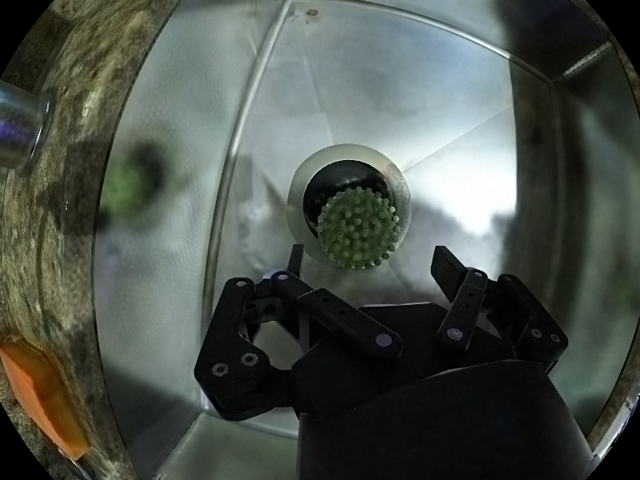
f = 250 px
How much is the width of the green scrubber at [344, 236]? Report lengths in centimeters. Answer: It measures about 6.1 centimeters.
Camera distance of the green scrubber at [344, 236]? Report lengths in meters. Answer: Looks like 0.188 meters.
